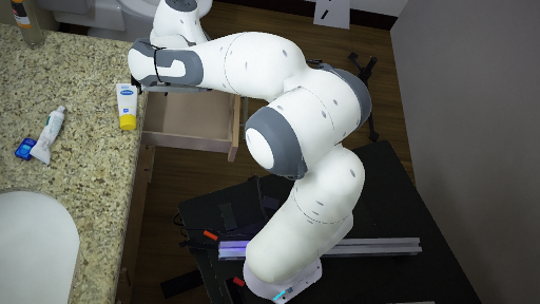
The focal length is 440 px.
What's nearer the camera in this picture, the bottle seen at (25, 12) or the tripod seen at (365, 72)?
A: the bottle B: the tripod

A: the bottle

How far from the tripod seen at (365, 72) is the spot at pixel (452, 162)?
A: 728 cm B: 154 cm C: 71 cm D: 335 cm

C: 71 cm

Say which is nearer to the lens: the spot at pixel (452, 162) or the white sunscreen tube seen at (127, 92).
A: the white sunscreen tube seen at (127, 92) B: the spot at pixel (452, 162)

A: the white sunscreen tube seen at (127, 92)

